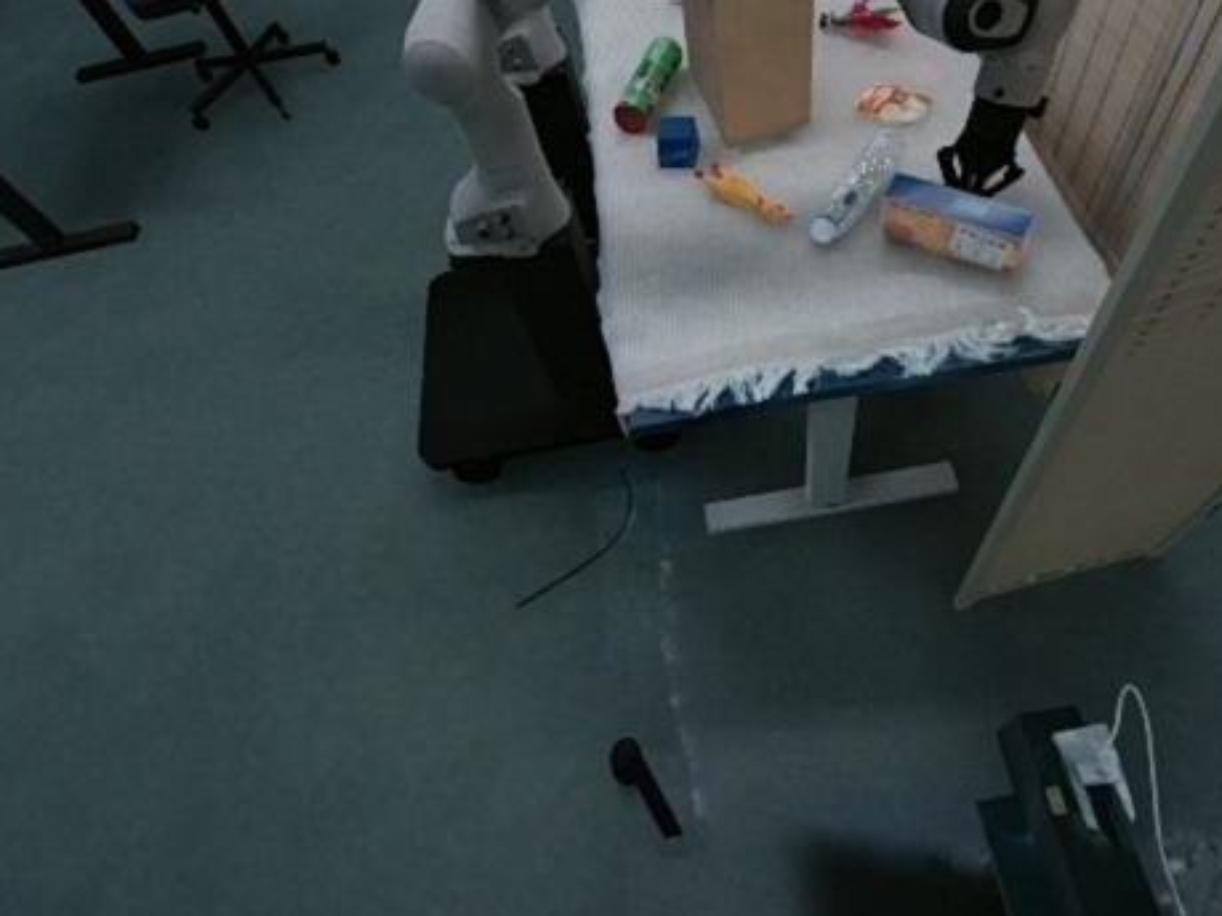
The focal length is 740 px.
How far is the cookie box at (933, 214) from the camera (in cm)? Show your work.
True size ≈ 20.6 cm
Edge pixels: (881, 198), (1024, 244)
Apparent size = √((1024 - 881)² + (244 - 198)²) = 150 px
Distance from the camera = focal length × true size / apparent size = 740 × 20.6 / 150 = 101.6 cm
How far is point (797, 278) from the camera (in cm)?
113.7
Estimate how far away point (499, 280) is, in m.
2.057
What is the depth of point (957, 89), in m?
1.304
